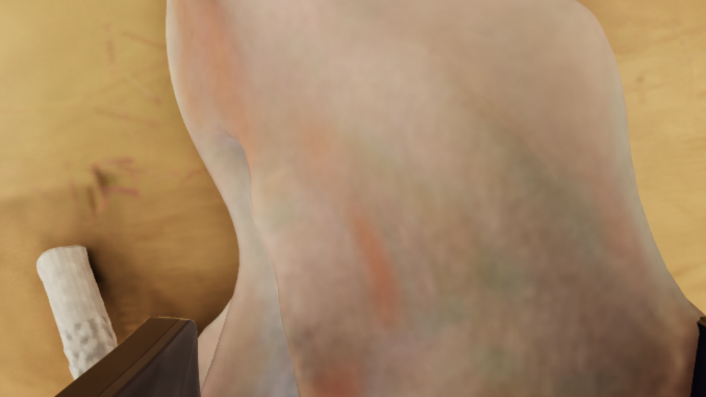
direct distance the white rope @ (x=61, y=282)–point (x=164, y=271) ... 27 mm
direct distance point (x=3, y=3)–point (x=55, y=27) ... 16 mm
direct distance point (x=648, y=106)–point (x=572, y=79) ... 70 mm
